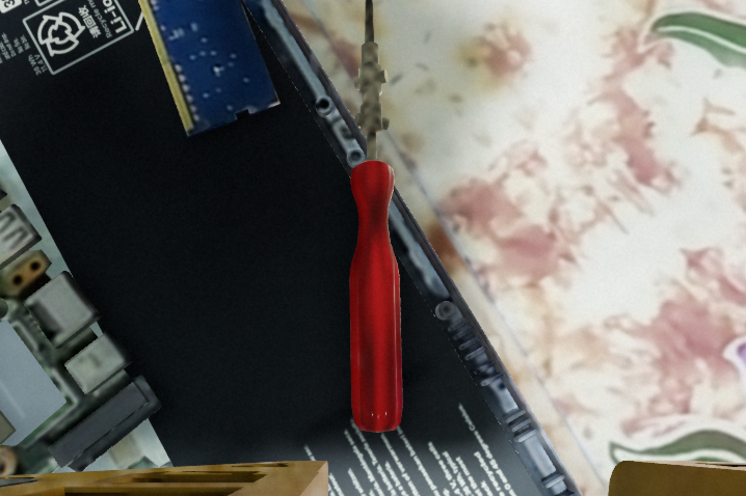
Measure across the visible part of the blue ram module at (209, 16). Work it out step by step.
True size ≈ 3.0 cm
Endpoints: (151, 38), (243, 5)
Apparent size = √((243 - 151)² + (38 - 5)²) = 98 px
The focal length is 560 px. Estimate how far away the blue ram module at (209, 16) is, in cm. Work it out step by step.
Distance from the camera = focal length · true size / apparent size = 560 · 3.0 / 98 = 17.1 cm
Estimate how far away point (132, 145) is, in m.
0.17
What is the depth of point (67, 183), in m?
0.17
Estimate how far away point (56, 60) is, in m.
0.17
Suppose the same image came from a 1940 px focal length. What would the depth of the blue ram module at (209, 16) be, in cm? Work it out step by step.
Distance from the camera = focal length · true size / apparent size = 1940 · 3.0 / 98 = 59.4 cm
